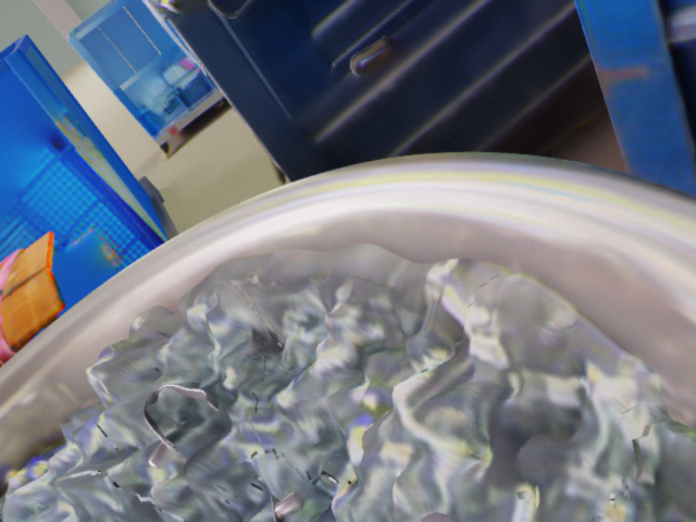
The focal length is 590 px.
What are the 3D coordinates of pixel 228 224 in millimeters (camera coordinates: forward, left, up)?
(255, 52, 16)

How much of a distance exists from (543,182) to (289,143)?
31.25 inches

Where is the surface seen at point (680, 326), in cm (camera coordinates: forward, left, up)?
(12.8, -7.2, -1.4)

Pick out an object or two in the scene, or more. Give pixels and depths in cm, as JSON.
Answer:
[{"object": "curved metal clip", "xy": [295, 504], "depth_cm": 18.5}]

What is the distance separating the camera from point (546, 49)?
1.02 metres

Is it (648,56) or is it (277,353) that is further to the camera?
(648,56)

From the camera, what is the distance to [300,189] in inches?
9.31

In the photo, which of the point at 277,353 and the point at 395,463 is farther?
the point at 277,353

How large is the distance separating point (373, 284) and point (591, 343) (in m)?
0.08

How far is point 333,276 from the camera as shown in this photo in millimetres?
225

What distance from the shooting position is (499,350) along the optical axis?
168 mm

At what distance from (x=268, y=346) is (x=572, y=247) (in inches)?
5.36

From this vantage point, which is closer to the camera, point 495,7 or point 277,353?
point 277,353

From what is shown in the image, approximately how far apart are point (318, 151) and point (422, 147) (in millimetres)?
195

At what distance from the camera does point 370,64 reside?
92.8 cm

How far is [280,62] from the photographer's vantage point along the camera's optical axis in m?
0.88

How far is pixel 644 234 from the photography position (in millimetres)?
130

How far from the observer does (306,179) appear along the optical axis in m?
0.24
